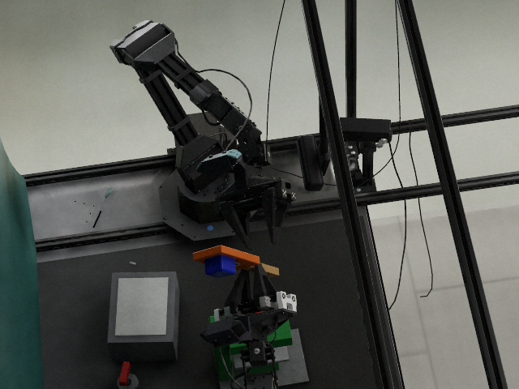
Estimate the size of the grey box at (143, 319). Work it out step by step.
Real size ≈ 17.8 cm
Edge pixels: (143, 272), (143, 361)
Apparent size = 361 − 272 = 89 px
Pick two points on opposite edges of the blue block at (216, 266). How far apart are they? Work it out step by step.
Real size ≈ 5.2 cm
Edge pixels: (205, 267), (235, 265)
Apparent size = √((235 − 205)² + (267 − 265)²) = 30 px
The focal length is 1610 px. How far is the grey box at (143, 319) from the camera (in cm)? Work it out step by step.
Distance = focal length × real size / apparent size = 1610 × 17.8 / 89 = 322.0 cm
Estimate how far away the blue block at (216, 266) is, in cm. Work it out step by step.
Distance = focal length × real size / apparent size = 1610 × 5.2 / 30 = 279.1 cm
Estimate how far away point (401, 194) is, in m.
3.35
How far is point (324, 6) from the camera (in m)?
3.46
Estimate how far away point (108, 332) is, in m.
3.15
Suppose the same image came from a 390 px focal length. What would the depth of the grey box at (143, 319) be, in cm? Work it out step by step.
Distance = focal length × real size / apparent size = 390 × 17.8 / 89 = 78.0 cm
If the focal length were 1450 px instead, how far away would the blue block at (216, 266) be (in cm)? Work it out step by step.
Distance = focal length × real size / apparent size = 1450 × 5.2 / 30 = 251.3 cm
